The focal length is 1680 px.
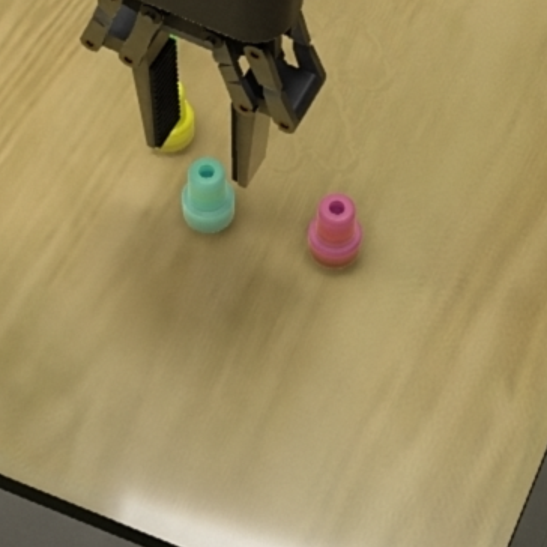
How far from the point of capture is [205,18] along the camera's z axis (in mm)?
668

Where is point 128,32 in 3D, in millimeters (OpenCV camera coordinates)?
(-64, -106, 731)

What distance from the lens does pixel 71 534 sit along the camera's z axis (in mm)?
1545

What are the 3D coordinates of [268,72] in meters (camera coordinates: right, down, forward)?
(-0.002, -0.082, 0.687)

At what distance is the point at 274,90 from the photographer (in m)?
0.699

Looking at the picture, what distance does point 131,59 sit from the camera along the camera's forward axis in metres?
0.728

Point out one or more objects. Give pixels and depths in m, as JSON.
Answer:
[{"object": "teal stepped cylinder", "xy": [199, 202], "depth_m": 0.824}, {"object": "pink stepped cylinder", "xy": [337, 227], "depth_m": 0.805}]

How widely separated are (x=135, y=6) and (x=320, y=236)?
170mm

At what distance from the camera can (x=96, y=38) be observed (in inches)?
28.66

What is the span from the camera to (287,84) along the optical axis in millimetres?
718

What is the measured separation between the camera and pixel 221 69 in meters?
0.702

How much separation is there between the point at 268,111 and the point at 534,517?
3.009 feet

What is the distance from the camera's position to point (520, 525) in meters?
1.552
